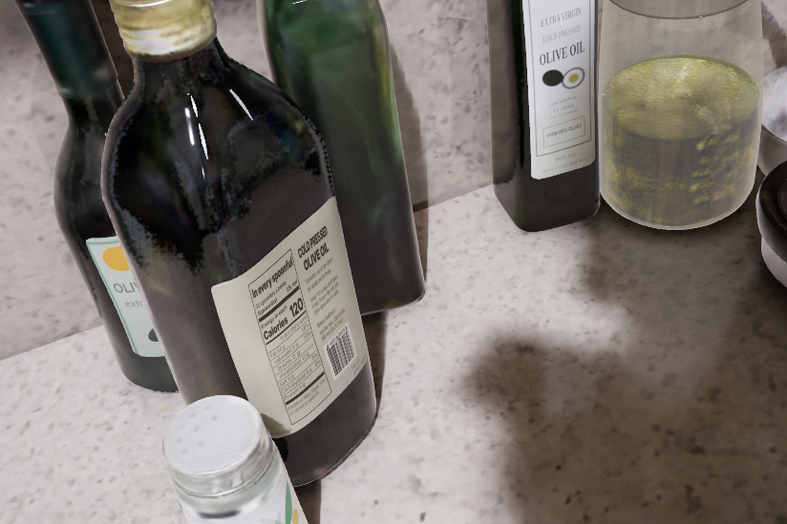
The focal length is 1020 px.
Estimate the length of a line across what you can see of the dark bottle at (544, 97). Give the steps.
Real size ≈ 6.5 cm
Opposite edges: (489, 97), (597, 97)
Size in pixels = 597 - 489 = 108 px
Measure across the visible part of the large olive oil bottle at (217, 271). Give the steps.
Real size ≈ 9.4 cm
Opposite edges: (142, 301), (340, 223)
Size in pixels = √((340 - 142)² + (301 - 223)²) = 213 px
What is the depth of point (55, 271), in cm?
58.7
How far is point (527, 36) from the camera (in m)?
0.538
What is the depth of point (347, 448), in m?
0.510
